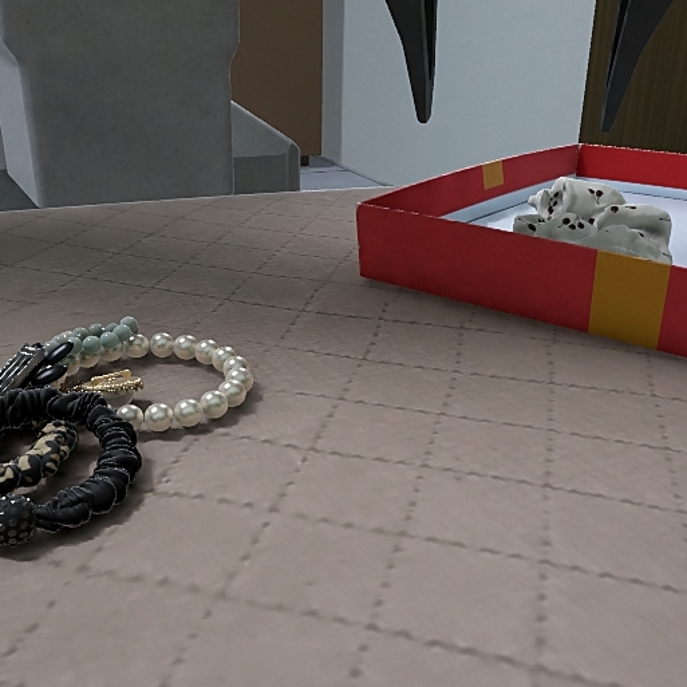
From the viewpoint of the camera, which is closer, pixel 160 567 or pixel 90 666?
pixel 90 666

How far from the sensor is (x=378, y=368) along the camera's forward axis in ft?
0.964

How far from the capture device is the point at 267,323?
33.1 centimetres

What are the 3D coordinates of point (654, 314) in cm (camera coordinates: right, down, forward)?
(11.7, -1.1, 29.2)

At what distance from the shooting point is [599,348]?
0.992 ft

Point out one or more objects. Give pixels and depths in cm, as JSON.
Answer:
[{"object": "black hair tie", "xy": [113, 482], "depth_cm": 20.9}, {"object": "white pearl bracelet", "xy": [185, 346], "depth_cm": 29.1}]

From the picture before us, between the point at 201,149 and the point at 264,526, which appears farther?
the point at 201,149

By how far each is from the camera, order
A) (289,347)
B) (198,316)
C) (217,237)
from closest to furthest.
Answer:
(289,347)
(198,316)
(217,237)

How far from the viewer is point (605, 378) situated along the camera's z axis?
0.280 meters

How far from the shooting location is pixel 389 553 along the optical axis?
0.623ft

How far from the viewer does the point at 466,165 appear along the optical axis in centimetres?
209.6

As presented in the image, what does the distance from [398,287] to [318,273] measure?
0.041 metres

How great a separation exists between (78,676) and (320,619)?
0.048 meters

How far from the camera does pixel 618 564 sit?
0.184 metres

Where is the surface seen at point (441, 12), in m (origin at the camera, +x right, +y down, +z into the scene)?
(0.256, -0.860, 2.094)

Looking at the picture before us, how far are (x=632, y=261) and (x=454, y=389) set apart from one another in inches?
3.28

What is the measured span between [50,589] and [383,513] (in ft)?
0.263

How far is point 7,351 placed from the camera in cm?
30.2
